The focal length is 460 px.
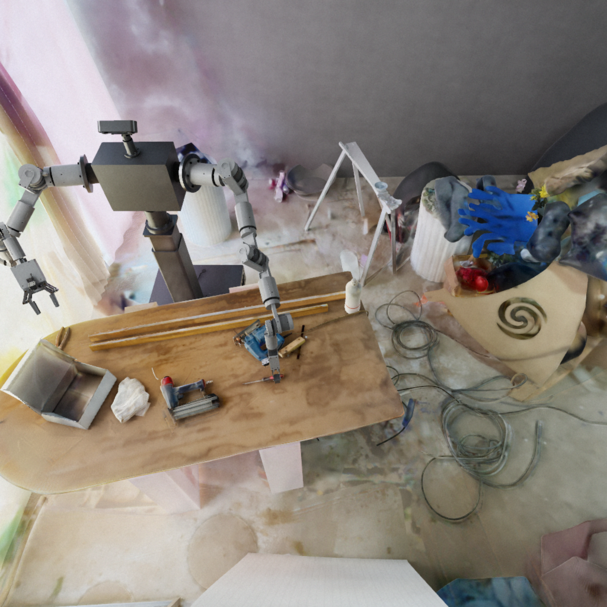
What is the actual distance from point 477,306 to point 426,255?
0.524 meters

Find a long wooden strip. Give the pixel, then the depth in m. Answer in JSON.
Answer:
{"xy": [176, 332], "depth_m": 2.220}

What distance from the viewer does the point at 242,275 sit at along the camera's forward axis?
3.042 meters

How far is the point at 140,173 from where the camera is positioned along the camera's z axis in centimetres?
197.5

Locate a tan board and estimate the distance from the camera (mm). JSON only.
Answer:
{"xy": [538, 364], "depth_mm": 2866}

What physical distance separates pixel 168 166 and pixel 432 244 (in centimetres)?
191.0

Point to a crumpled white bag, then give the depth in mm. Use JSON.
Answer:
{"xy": [125, 399], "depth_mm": 2055}

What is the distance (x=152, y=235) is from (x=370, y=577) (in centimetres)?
185.9

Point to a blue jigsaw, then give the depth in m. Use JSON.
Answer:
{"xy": [251, 333], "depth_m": 2.195}

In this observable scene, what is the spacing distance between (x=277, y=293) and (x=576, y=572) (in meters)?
2.044

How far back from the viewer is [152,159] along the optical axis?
1.956 m

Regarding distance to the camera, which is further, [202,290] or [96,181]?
[202,290]

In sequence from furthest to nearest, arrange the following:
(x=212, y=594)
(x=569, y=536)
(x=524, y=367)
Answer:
(x=524, y=367) > (x=569, y=536) > (x=212, y=594)

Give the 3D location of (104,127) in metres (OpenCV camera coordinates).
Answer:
(-0.782, -0.691, 1.822)

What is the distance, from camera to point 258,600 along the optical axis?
1.509m

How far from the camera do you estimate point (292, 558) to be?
2.385 m

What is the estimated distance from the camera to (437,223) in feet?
9.929

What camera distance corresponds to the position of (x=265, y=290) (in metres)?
1.838

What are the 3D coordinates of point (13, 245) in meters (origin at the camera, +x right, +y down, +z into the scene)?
(-1.125, -0.227, 1.800)

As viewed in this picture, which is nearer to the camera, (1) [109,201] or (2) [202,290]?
(1) [109,201]

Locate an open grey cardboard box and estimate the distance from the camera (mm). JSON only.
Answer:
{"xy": [45, 393], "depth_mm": 1985}

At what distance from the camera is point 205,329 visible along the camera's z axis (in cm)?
224.1
